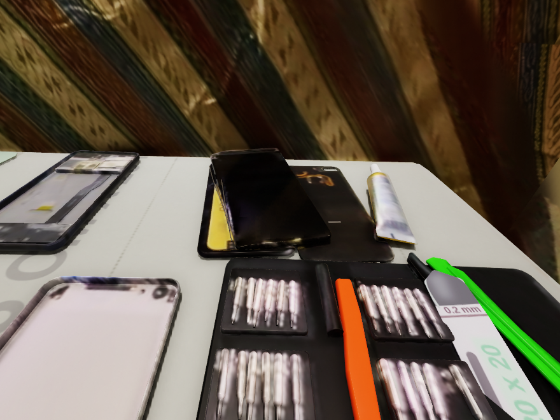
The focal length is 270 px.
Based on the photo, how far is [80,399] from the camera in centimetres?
11.3

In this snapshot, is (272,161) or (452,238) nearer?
(452,238)

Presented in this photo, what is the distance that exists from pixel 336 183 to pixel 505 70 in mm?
218

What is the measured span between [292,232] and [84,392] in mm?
137

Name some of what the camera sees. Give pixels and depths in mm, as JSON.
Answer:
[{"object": "flat pry blade", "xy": [517, 391], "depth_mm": 125}, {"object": "black screwdriver bit case", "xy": [290, 376], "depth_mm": 121}, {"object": "black screen", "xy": [260, 212], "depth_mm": 213}]

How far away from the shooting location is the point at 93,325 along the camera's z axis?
0.138 m

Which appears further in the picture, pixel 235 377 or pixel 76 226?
pixel 76 226

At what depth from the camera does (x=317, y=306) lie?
155 millimetres

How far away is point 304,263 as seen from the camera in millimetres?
181

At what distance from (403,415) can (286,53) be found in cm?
28.4

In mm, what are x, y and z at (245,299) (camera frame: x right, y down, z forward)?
(-19, 49, 152)

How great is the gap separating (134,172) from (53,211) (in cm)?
8.0

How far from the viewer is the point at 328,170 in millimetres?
303

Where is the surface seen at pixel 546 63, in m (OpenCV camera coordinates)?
(0.278, -0.155, 0.285)

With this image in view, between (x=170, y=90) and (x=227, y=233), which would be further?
(x=170, y=90)

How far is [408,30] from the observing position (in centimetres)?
25.7

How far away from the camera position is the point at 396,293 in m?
0.159

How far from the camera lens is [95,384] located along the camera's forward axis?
0.117 meters
